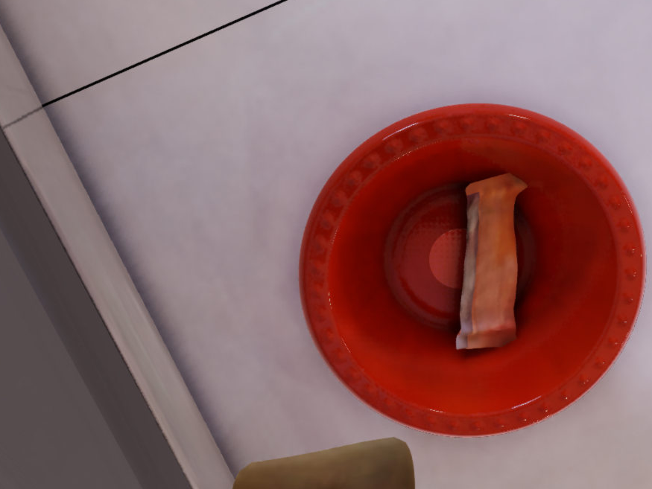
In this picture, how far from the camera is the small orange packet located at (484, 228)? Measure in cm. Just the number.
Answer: 35.4
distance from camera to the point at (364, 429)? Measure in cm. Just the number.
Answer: 39.1
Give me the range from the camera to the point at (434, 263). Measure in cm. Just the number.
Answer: 36.9
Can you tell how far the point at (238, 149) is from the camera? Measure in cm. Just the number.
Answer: 36.6
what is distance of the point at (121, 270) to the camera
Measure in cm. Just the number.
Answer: 35.3
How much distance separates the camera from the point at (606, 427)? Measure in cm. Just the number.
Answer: 38.3
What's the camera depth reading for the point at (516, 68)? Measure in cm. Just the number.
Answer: 35.1
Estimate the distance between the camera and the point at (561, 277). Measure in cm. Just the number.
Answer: 35.1
